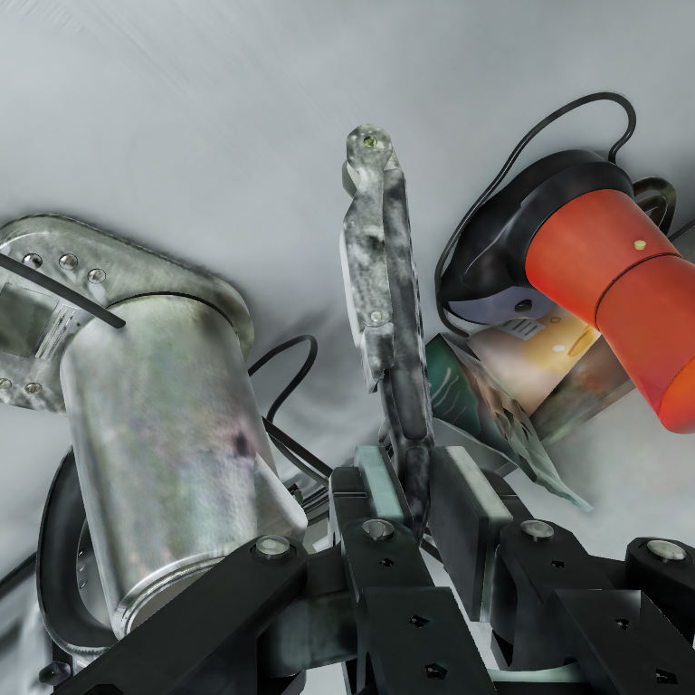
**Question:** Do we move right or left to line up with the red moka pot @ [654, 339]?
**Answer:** It's right for the red moka pot @ [654, 339].

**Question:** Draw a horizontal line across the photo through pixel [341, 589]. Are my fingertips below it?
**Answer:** No.

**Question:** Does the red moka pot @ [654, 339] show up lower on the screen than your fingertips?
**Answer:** No.

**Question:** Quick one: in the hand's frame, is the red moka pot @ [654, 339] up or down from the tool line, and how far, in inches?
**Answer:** It's 1.5 inches down in the gripper's frame.

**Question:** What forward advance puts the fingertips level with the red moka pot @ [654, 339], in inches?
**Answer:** Something like 11.4 inches.

